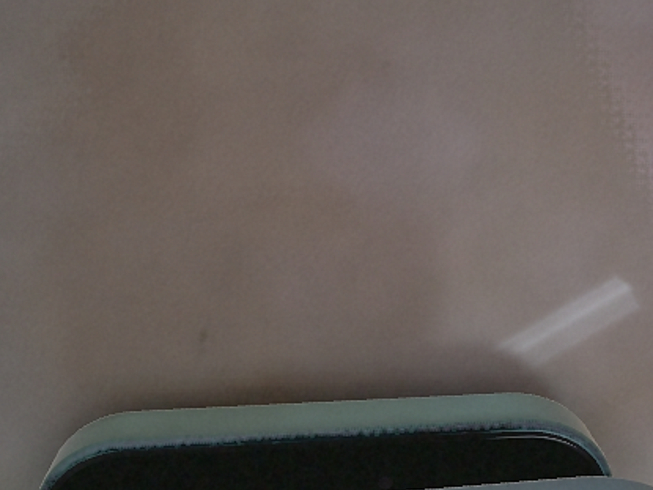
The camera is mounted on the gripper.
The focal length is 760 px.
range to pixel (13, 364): 10cm
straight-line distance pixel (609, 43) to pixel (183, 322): 6cm
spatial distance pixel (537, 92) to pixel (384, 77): 2cm
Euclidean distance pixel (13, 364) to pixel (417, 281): 5cm
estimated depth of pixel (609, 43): 9cm
